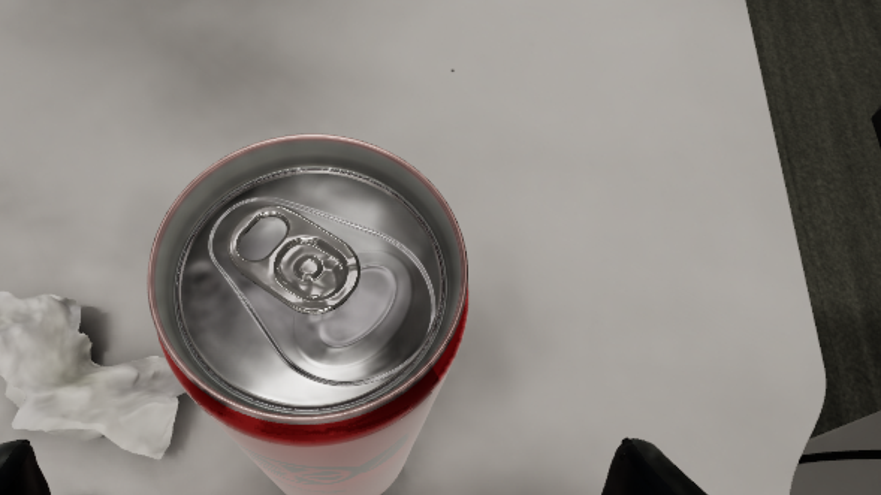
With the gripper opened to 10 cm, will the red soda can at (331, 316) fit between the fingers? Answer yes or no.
yes
